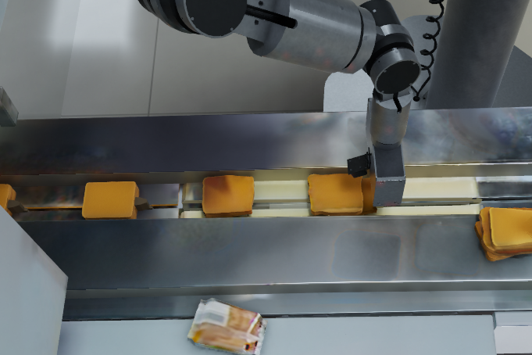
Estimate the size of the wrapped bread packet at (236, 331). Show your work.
True span: about 11.2 cm
Edge pixels: (194, 317), (262, 340)
Span in the image = sqrt((262 - 194)^2 + (340 - 317)^2) = 72 px
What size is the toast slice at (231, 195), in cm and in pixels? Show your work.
True span: about 8.7 cm
Edge pixels: (202, 195), (254, 195)
Span in the image = 254 - 202 = 52 px
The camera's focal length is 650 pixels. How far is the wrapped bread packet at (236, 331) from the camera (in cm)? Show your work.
Depth = focal length * true span / span in the image = 650 * 11.2 / 72 = 101.1 cm
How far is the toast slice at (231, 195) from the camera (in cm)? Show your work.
Depth = focal length * true span / span in the image = 650 * 8.7 / 52 = 108.7 cm
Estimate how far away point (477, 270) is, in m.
1.017
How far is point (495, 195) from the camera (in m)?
1.114
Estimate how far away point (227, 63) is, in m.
2.207
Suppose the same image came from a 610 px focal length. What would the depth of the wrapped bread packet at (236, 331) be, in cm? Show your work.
Depth = focal length * true span / span in the image = 610 * 11.2 / 72 = 94.9 cm
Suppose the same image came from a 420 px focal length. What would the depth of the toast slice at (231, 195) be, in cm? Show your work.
Depth = focal length * true span / span in the image = 420 * 8.7 / 52 = 70.3 cm
